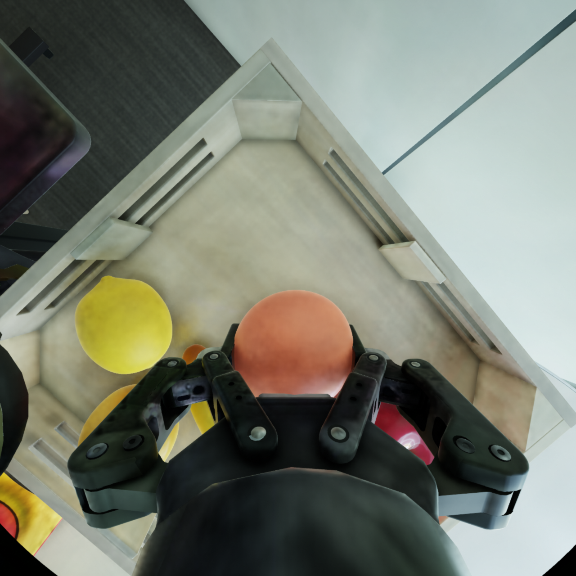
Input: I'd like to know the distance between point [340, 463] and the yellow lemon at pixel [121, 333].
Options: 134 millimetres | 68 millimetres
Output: 134 millimetres
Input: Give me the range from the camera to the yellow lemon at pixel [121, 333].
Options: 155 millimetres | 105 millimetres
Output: 155 millimetres
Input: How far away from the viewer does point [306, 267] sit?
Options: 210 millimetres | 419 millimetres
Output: 210 millimetres
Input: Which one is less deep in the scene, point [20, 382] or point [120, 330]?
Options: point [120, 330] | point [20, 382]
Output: point [20, 382]
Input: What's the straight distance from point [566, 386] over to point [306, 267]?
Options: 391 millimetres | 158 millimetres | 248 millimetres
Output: 248 millimetres
